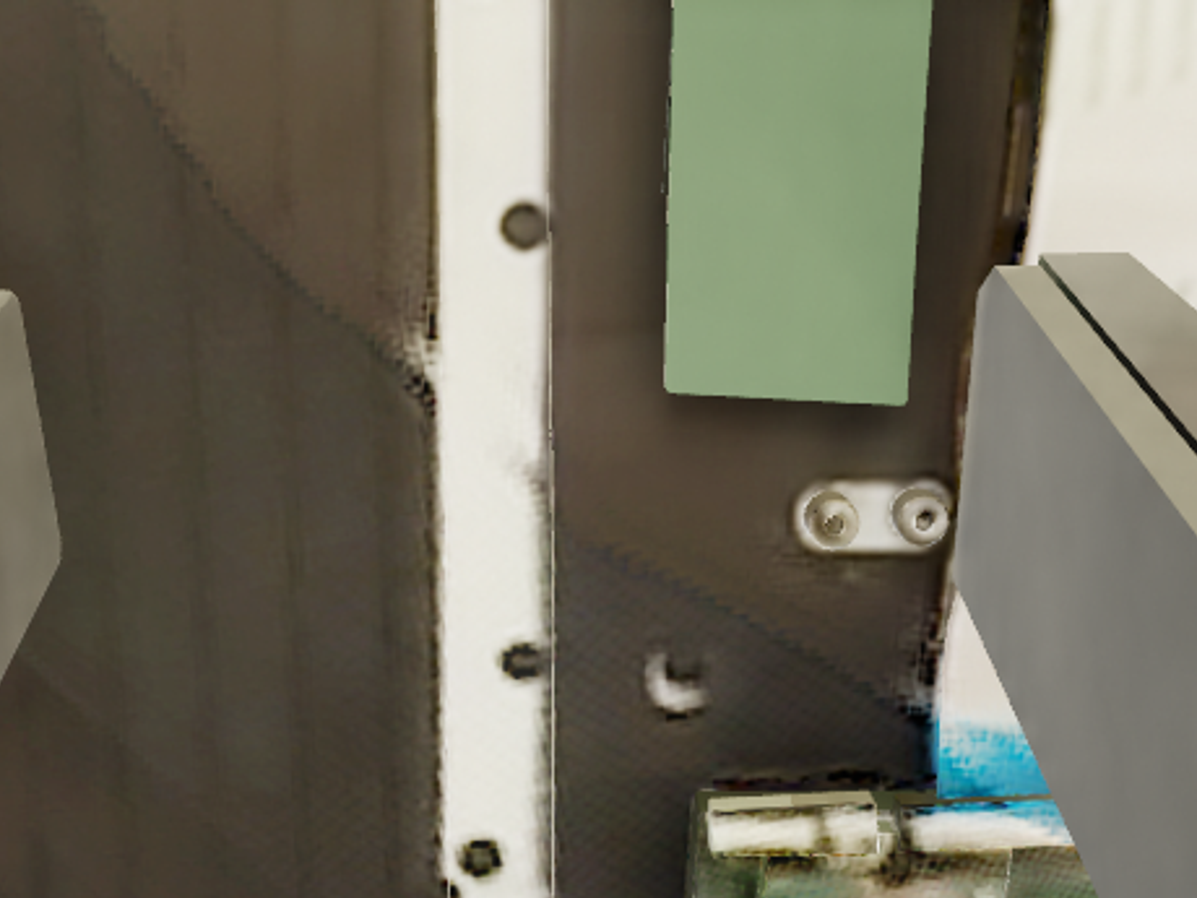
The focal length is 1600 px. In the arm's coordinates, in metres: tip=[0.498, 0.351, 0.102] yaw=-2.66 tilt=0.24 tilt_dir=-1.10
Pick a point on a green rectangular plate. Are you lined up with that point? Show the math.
Green rectangular plate: at (828, 170)
Going straight down, the gripper lands at: (511, 282)
Gap right in the picture ≈ 0.025 m
Gap up in the picture ≈ 0.009 m
Picture right, in the arm's axes = (cos(yaw), sin(yaw)) = (cos(-2.66), sin(-2.66)) = (-0.886, -0.463)
Picture up, in the arm's axes = (-sin(yaw), cos(yaw)) = (0.463, -0.886)
Move = gap right × picture right + gap up × picture up = 0.025 × (-0.886, -0.463) + 0.009 × (0.463, -0.886) = (-0.018, -0.020) m
New position = tip + move = (0.498, 0.351) + (-0.018, -0.020) = (0.480, 0.331) m
Length of the move = √((-0.018)² + (-0.020)²) = 0.027 m
Lined up (within 0.02 m)? 0.027 ≥ 0.02, so no
